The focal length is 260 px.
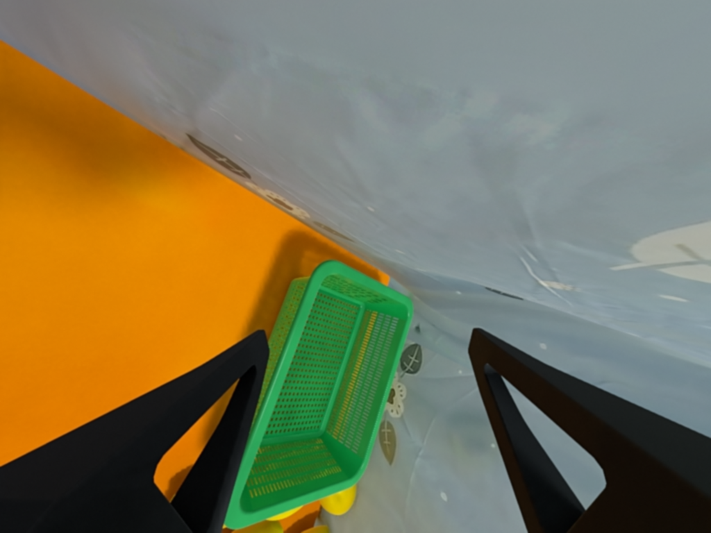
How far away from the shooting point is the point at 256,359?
0.339ft

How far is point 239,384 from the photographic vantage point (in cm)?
10.0

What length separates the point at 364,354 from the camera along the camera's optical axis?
0.522m

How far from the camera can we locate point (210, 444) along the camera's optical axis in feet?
0.288

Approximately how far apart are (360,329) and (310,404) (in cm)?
16.9

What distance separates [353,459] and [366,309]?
0.895 feet

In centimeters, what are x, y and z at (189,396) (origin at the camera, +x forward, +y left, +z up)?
(6.6, 4.2, -3.3)

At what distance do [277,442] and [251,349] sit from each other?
441 millimetres

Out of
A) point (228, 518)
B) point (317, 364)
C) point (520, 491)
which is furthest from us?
point (317, 364)

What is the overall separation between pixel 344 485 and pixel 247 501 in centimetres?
17.4

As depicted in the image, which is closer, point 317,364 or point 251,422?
point 251,422

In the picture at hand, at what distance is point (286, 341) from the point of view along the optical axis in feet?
1.055

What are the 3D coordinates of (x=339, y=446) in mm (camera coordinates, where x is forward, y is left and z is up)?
(487, 31, -340)

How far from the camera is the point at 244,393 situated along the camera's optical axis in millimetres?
98

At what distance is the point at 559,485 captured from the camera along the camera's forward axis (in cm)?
7.8

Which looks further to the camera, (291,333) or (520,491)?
(291,333)

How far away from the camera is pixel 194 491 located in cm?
8.0
